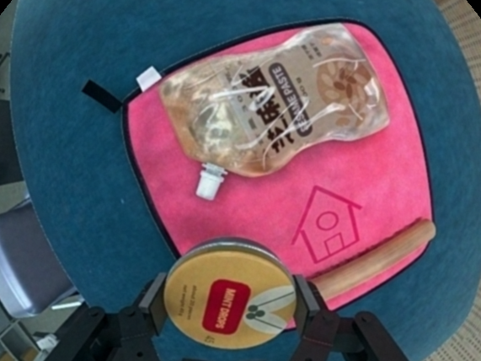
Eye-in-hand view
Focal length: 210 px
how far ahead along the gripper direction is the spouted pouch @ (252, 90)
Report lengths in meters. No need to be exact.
About 0.03 meters
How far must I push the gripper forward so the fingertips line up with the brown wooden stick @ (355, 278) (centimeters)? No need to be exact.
About 3 centimeters
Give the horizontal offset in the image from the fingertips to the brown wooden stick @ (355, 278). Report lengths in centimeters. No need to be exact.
Right by 11 centimeters
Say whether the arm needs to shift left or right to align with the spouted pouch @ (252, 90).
Right
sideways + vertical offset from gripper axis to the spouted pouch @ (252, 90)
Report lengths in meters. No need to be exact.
Right by 0.01 meters; up by 0.13 meters
